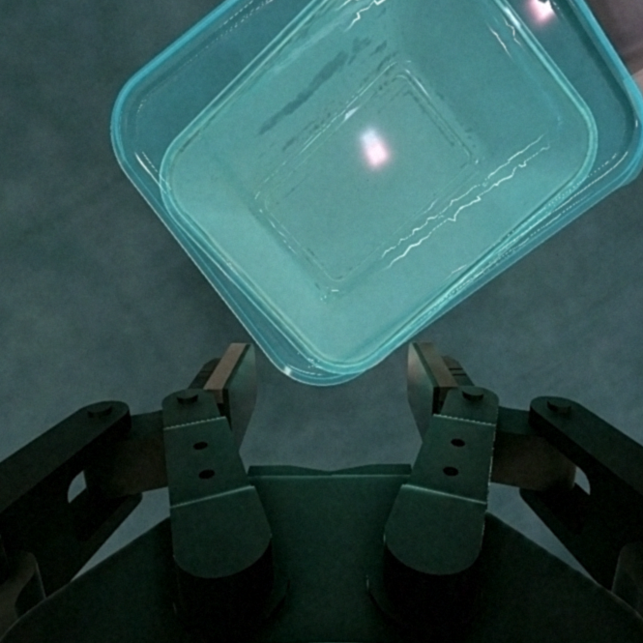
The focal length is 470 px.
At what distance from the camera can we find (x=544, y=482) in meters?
0.105

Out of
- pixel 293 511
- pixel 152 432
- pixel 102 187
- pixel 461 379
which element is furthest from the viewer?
pixel 102 187

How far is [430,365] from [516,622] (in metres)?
0.079

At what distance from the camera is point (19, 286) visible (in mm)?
243

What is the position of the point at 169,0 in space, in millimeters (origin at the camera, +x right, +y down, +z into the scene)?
(-70, -149, 218)

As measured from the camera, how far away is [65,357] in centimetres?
24.8

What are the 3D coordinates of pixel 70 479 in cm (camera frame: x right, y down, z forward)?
(-4.8, 3.0, 9.1)

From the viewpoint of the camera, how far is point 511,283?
23.6cm

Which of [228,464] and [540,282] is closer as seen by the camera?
[228,464]

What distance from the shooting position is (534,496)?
0.106 m

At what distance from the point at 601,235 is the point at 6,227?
0.299 meters

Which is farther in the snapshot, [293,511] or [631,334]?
[631,334]

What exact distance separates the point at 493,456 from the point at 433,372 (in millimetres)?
28

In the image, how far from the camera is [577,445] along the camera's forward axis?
0.297 feet

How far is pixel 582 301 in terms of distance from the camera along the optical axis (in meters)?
0.236

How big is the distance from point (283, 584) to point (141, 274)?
20.6cm

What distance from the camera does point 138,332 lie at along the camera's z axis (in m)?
0.245
